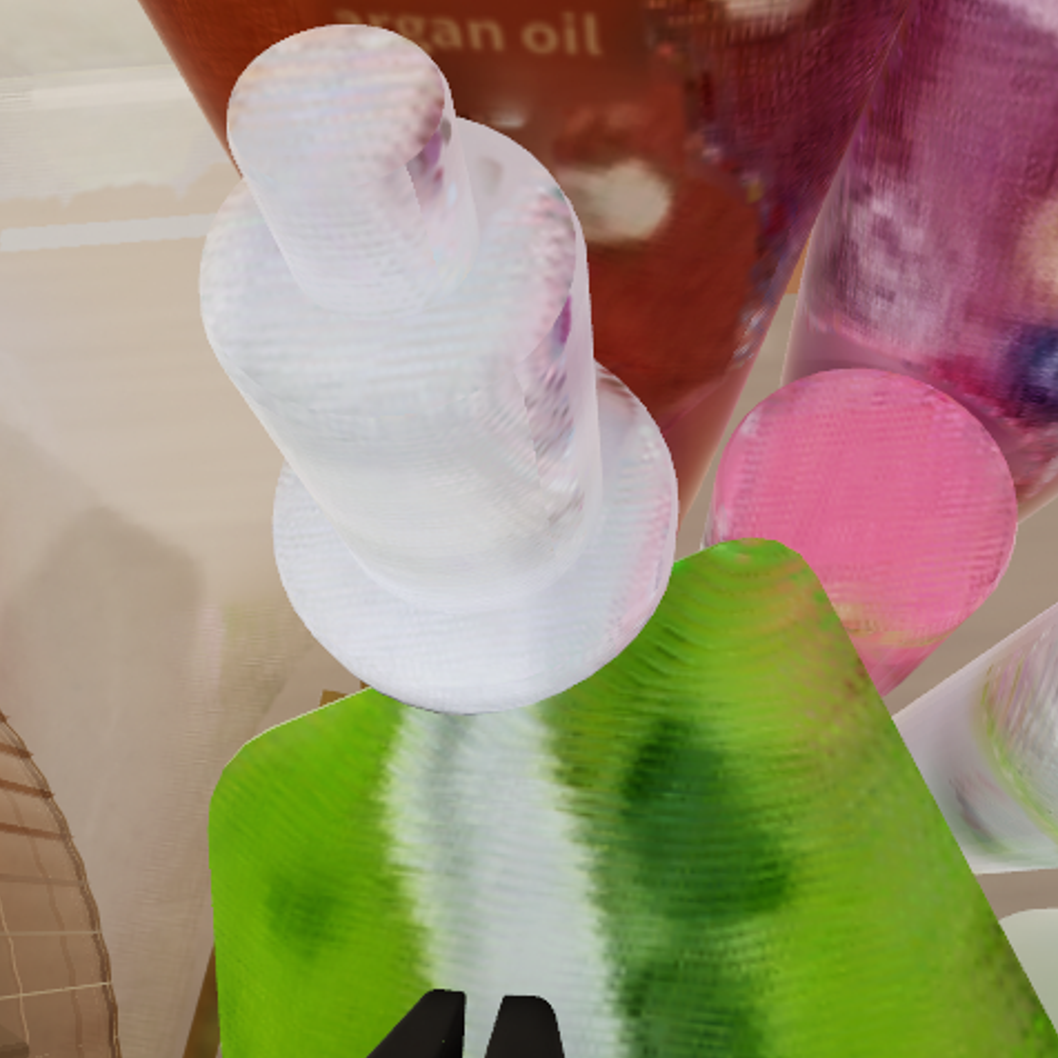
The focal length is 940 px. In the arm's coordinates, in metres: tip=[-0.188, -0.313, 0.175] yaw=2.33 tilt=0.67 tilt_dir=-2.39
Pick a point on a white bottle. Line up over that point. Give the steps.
White bottle: at (478, 647)
Spot straight below the gripper: (553, 966)
Gap right in the image ≈ -0.001 m
Gap up in the image ≈ 0.035 m
Image right, in the arm's axes = (cos(yaw), sin(yaw)) = (cos(2.33), sin(2.33)) = (-0.688, 0.725)
Image up, in the arm's axes = (-sin(yaw), cos(yaw)) = (-0.725, -0.688)
Move = gap right × image right + gap up × image up = -0.001 × (-0.688, 0.725) + 0.035 × (-0.725, -0.688) = (-0.025, -0.025) m
Goal = tip + move = (-0.188, -0.313) + (-0.025, -0.025) = (-0.213, -0.338) m
Length of the move = √((-0.025)² + (-0.025)²) = 0.035 m
Lined up before the move (within 0.02 m)? 0.035 ≥ 0.02, so no
